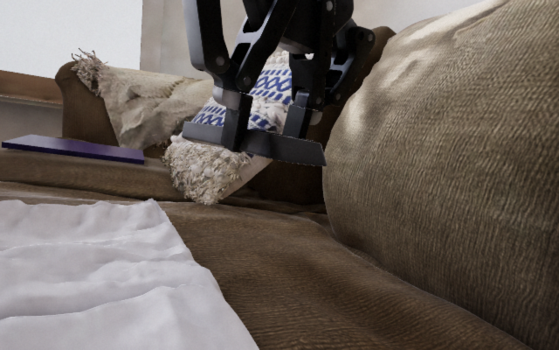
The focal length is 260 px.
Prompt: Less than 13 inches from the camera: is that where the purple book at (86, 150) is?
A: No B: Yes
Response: A

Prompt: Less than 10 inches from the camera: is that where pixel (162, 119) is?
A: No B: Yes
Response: A

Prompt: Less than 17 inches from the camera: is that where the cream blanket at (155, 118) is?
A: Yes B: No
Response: B

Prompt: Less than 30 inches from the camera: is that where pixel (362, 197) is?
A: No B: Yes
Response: B

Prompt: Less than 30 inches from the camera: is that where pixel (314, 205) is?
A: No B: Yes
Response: B

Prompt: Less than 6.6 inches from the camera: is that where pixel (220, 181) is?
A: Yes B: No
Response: B

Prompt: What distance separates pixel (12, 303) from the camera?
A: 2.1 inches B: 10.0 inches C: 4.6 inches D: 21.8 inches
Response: C

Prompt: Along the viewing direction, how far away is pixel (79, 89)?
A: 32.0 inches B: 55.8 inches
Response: A

